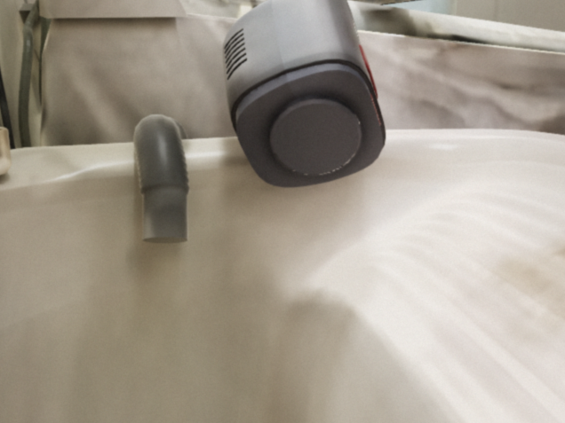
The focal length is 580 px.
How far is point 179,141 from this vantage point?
1.349 feet

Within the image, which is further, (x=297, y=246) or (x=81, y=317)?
(x=297, y=246)

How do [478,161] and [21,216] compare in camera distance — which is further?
[478,161]

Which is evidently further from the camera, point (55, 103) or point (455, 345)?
point (55, 103)

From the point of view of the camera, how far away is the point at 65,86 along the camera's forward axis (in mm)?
497

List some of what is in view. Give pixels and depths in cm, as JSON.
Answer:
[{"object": "grey drain hose", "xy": [159, 225], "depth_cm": 37.5}]

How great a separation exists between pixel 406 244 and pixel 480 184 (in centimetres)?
7.3

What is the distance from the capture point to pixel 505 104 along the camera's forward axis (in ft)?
1.840

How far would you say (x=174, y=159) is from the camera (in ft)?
1.283

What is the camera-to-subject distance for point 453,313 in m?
0.328

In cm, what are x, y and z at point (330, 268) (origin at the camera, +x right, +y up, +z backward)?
(3.7, -4.4, -44.6)

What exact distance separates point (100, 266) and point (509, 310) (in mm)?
269

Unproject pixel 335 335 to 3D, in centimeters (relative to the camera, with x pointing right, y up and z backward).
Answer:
(3.6, -8.5, -39.7)

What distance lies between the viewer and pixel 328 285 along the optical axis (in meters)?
0.432

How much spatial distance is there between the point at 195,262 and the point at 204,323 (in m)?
0.046

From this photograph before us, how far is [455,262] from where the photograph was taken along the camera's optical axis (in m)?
0.370

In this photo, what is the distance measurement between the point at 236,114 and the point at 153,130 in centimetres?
6.8

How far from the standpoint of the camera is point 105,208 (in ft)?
1.352
